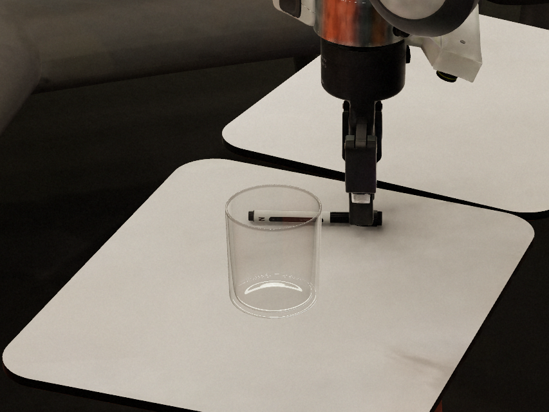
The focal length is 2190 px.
Estimate the camera's range to the glass cup at (284, 288).
=> The glass cup at (284, 288) sits about 1.83 m away.
Could you work out the distance between the glass cup at (284, 288) and the point at (164, 39)?
=> My estimate is 1.12 m.
depth from camera for the point at (164, 39)
=> It's roughly 2.91 m from the lens.
what depth is the point at (6, 340) at
=> I'd estimate 3.03 m.
